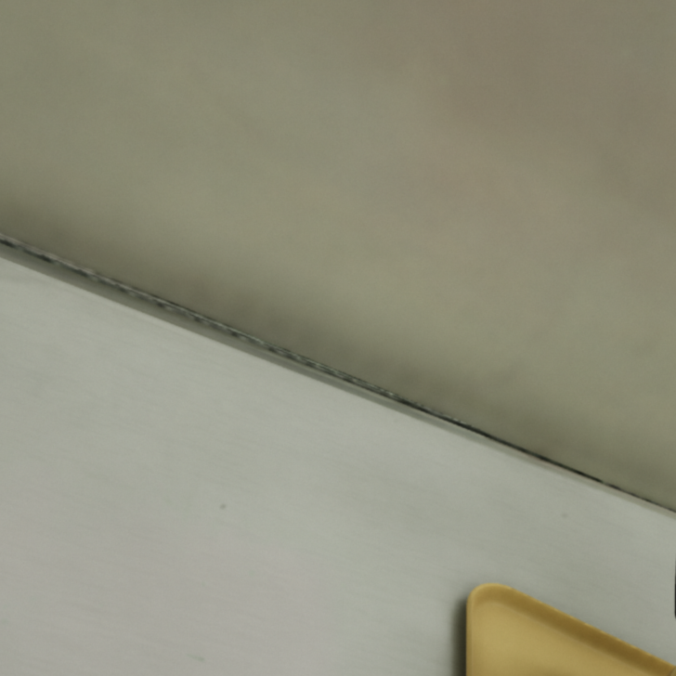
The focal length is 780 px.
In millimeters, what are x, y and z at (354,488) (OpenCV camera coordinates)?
(11, 104, 538)

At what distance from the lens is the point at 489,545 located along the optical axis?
0.555 m

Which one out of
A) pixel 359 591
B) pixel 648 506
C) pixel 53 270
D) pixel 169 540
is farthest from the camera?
pixel 648 506

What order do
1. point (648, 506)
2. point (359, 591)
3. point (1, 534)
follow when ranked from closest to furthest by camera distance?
point (1, 534)
point (359, 591)
point (648, 506)

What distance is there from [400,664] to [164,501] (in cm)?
16.1

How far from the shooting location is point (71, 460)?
1.460ft

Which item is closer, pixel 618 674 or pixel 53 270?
pixel 618 674

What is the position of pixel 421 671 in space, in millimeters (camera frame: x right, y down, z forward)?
(46, 185, 434)

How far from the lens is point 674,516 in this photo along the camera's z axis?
74.1cm

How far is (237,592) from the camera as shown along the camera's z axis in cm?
42.1

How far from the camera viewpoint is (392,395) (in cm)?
69.3

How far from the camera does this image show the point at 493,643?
47.2 centimetres

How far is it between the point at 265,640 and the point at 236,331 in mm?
307

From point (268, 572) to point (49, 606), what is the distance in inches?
4.85

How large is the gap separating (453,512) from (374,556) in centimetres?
9.7

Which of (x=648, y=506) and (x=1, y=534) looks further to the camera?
(x=648, y=506)

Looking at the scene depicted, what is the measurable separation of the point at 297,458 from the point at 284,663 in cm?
16.2

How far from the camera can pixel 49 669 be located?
1.122 ft

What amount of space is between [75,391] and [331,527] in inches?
7.21

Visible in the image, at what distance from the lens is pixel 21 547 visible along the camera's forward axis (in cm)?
38.5

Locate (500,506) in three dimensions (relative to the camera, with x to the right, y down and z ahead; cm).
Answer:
(12.4, 12.9, 60.0)

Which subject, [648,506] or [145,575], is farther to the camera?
[648,506]

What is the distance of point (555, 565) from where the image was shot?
57.1 cm
